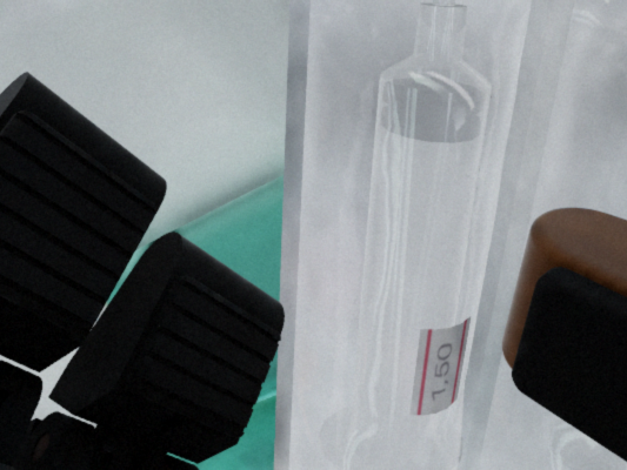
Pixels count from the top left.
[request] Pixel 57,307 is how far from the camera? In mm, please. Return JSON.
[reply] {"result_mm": 72}
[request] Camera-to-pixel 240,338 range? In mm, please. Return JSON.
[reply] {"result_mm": 90}
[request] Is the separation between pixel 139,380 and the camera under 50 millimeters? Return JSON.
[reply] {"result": false}
